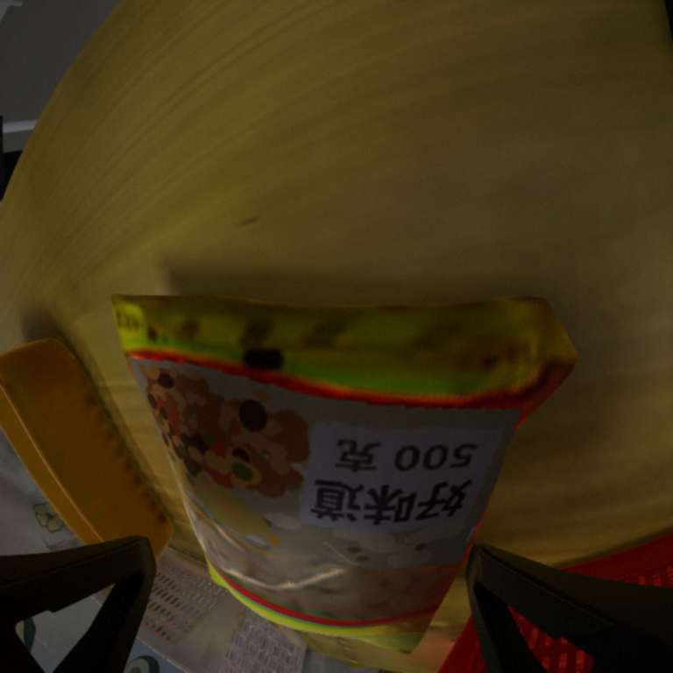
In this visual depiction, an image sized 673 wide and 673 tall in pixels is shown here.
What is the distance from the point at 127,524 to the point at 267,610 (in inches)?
6.75

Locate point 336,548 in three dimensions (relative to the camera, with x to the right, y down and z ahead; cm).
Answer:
(0.0, 5.2, 7.5)

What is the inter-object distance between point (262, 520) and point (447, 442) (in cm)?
5.0

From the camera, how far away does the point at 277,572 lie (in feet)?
0.28

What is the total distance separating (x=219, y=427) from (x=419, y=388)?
0.05 metres

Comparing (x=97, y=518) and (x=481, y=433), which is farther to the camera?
(x=97, y=518)

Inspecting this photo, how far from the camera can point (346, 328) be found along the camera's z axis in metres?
0.07

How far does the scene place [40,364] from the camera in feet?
0.55

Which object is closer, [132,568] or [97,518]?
[132,568]

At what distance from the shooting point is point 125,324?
0.10 meters

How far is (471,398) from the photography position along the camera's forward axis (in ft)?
0.22

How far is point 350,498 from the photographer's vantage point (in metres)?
0.07

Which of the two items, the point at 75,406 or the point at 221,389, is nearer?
the point at 221,389

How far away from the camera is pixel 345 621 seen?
91mm

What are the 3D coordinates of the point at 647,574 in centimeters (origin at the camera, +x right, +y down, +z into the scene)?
(13.2, 10.1, 7.9)

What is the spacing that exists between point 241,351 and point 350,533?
52 millimetres

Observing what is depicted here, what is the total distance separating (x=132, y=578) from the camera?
2.77 inches
